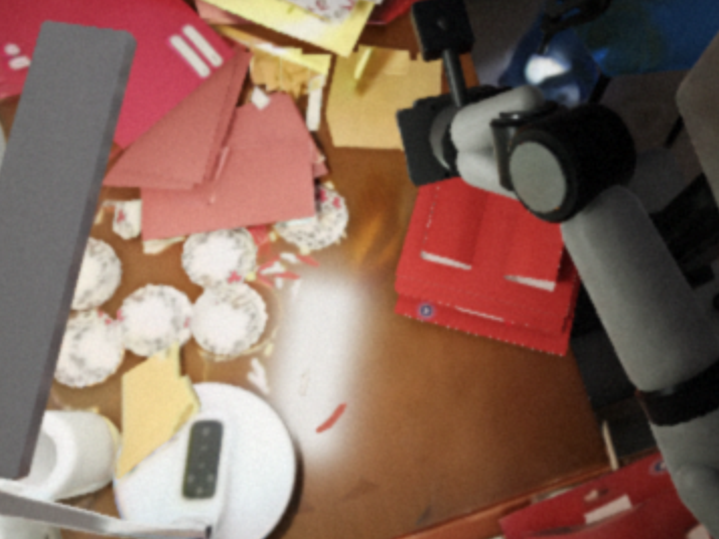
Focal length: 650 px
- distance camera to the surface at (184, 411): 677 millimeters.
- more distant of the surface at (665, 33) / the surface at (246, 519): The surface at (665, 33).
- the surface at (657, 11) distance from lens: 1040 millimeters.
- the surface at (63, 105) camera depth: 366 millimeters.
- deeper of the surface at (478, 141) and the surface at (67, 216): The surface at (478, 141).
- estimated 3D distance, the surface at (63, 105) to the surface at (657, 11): 1004 millimeters.
